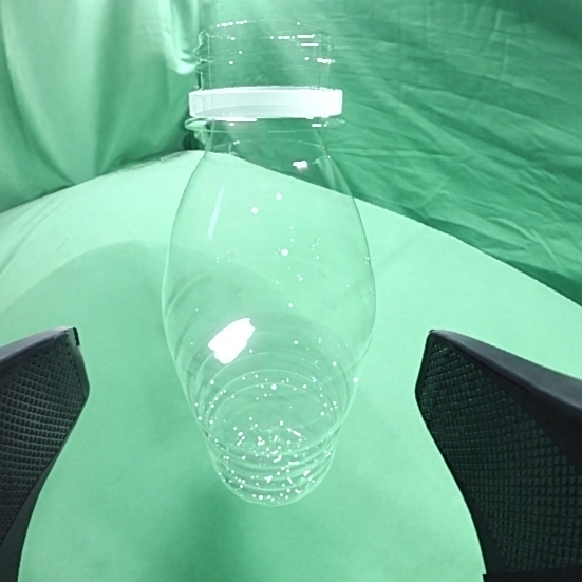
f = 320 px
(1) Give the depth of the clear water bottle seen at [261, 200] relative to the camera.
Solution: around 54 millimetres
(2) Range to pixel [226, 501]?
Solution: around 136 millimetres
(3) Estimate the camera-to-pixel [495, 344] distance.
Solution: around 227 millimetres
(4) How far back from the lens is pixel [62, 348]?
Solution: around 63 millimetres
